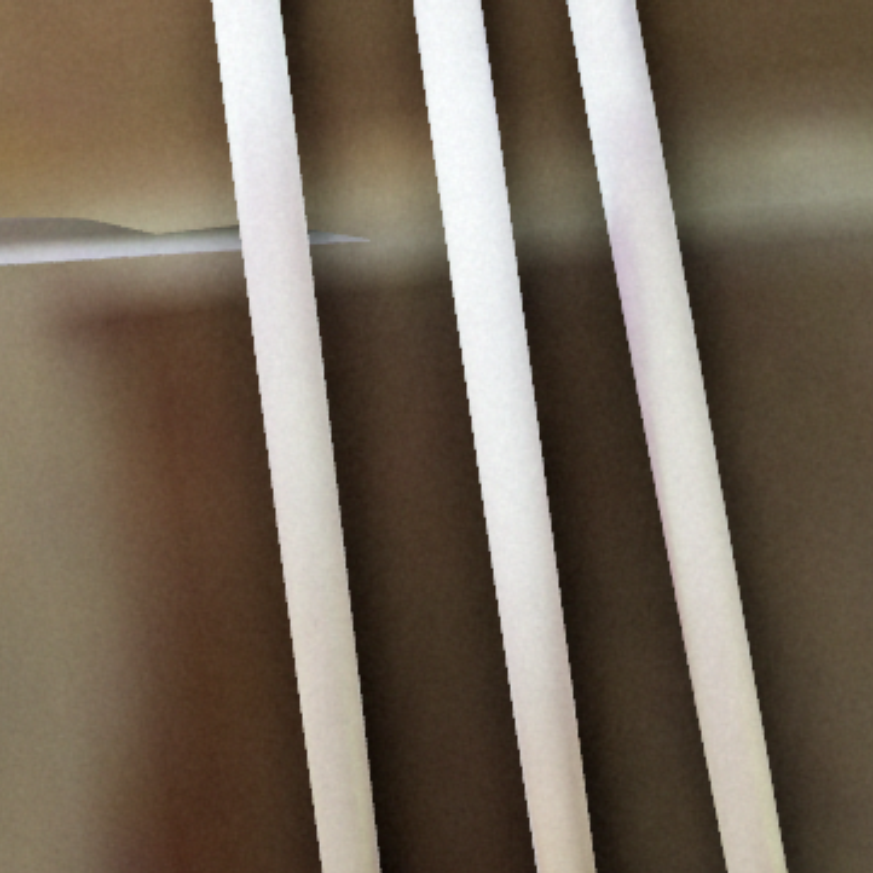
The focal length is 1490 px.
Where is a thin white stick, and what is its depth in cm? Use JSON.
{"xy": [596, 37], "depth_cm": 26.8}
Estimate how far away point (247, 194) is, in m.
0.253
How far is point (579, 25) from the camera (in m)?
0.271
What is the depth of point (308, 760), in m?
0.234
